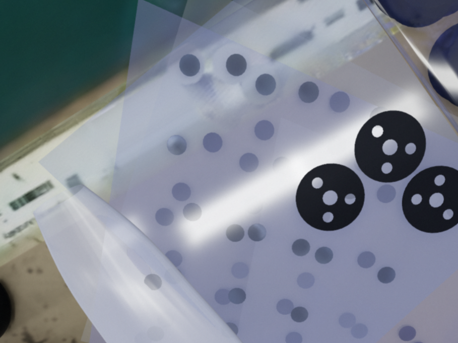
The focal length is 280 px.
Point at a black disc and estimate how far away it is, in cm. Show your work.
Pixel: (399, 132)
Edge pixels: (363, 172), (416, 119)
Size in pixels = sqrt((416 - 363)^2 + (172 - 119)^2) = 75 px
True size ≈ 4.7 cm
Depth = focal length * true size / size in pixels = 280 * 4.7 / 75 = 17.5 cm
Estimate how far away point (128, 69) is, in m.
0.188
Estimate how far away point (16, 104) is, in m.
0.192
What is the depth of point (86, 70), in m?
0.188
